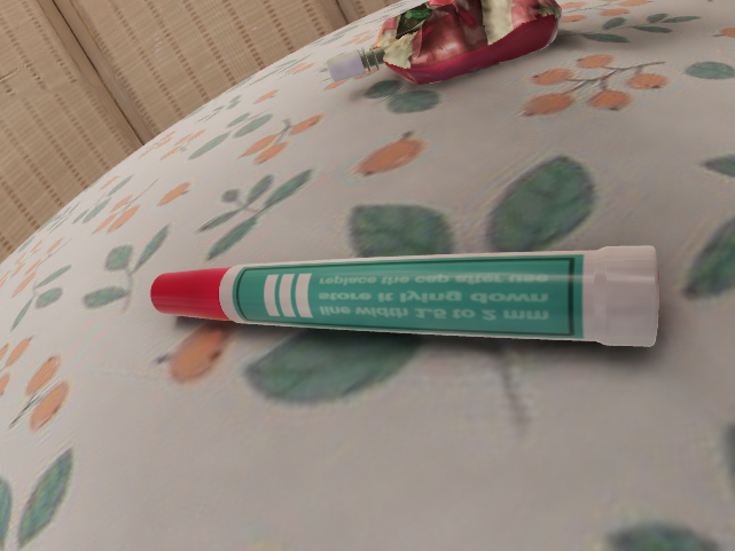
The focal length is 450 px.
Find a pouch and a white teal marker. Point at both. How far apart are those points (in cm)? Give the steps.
Pouch: pixel (484, 20), depth ≈ 18.8 cm
White teal marker: pixel (461, 284), depth ≈ 8.0 cm
Offset across the image ≈ 14.2 cm
Depth offset = 18.8 - 8.0 = 10.8 cm
Straight-line distance = √(offset across the image² + depth offset²) = √(14.2² + 10.8²) = 17.8 cm
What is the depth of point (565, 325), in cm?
7.1
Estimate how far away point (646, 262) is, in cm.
6.2
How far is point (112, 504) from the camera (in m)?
0.096
